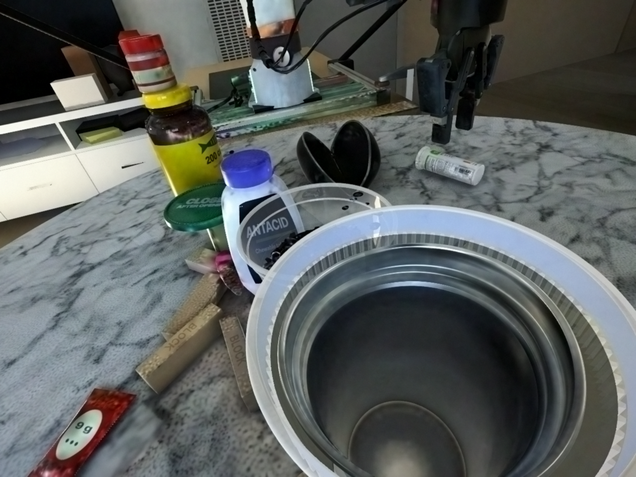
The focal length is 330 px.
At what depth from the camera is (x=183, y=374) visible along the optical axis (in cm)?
26.8

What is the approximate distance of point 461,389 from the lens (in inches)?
6.84

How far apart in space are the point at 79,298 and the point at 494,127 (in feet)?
2.19

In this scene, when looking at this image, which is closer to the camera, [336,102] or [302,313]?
[302,313]

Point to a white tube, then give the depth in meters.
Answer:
(469, 173), 0.423 meters

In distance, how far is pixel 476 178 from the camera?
42.8cm

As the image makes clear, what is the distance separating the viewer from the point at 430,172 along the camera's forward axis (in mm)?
479

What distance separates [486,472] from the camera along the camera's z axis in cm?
14.6

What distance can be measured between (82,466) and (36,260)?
31.6 centimetres

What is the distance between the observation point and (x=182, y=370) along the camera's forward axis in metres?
0.27

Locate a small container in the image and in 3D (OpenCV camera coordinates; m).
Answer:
(148, 66), at (-0.189, -0.192, 0.366)

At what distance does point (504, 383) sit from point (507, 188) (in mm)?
351

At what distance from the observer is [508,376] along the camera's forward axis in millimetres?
135

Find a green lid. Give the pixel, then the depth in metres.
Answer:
[191, 204], 0.351 metres

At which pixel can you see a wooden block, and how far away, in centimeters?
(164, 370), 25.4 centimeters

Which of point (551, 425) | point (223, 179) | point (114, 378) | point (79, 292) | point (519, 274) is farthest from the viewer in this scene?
point (223, 179)

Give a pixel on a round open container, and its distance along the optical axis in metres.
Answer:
[496, 350], 0.141 metres

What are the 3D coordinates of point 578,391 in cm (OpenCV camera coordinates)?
(7.3, 4.3, 9.1)

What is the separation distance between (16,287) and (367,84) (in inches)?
32.73

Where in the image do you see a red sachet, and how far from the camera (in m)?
(73,454), 0.222 m

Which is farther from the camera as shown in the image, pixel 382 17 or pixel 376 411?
pixel 382 17

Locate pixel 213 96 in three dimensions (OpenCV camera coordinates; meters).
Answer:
(-0.340, -0.463, 1.064)

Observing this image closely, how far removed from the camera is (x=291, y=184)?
504 mm
